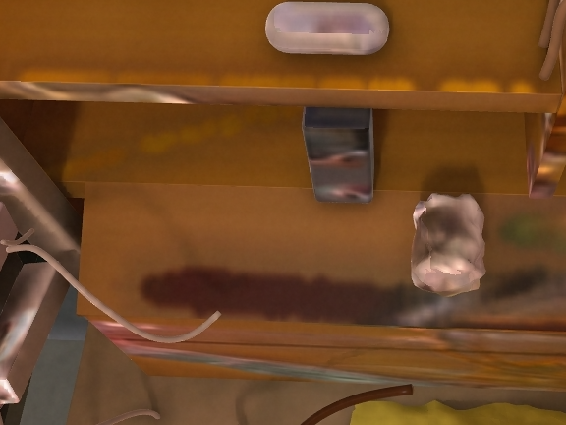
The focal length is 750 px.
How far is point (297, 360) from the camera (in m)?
0.616
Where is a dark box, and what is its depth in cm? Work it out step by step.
Location: (348, 178)
Edges: (307, 155), (374, 155)
Apparent span = 374 - 307 = 67 px
Actual span ≈ 4.4 cm
Distance from the camera = focal length * actual span / apparent span = 750 * 4.4 / 67 = 49.3 cm
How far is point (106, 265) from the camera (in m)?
0.527
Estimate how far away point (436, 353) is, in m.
0.582
